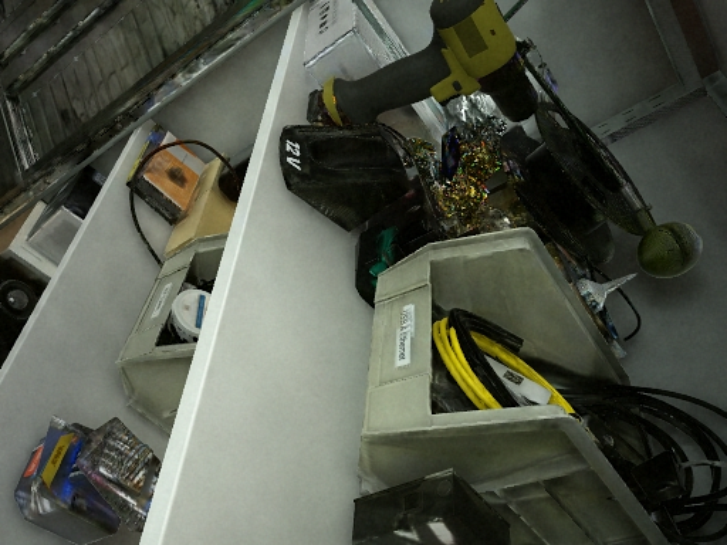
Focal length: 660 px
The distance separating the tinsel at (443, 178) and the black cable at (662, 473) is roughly thirty-seven centimetres.
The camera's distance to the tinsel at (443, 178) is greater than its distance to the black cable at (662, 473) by twenty-three centimetres.
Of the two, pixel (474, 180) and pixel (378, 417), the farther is pixel (474, 180).
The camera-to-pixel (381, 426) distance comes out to forty-seven centimetres.
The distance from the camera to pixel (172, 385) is seventy-five centimetres.
